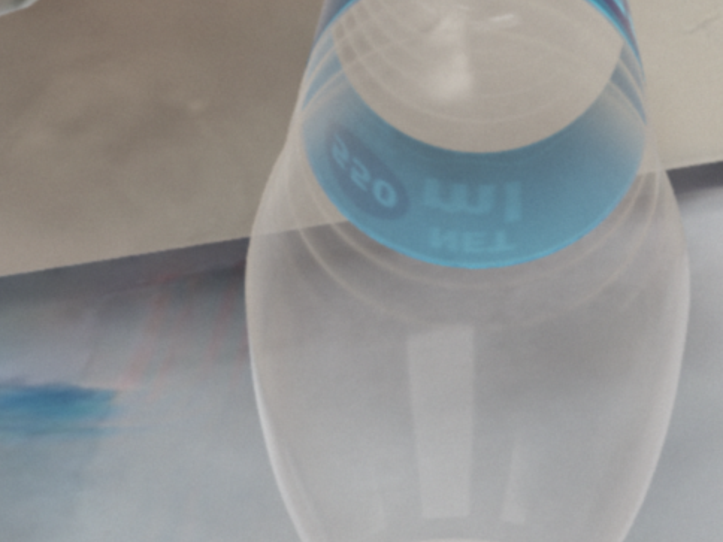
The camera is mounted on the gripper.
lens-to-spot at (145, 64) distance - 31.5 centimeters.
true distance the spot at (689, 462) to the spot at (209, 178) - 16.7 centimeters.
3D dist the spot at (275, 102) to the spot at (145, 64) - 3.6 centimeters.
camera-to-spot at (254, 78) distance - 31.4 centimeters.
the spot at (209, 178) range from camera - 33.6 centimeters.
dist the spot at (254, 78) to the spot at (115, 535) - 13.1 centimeters.
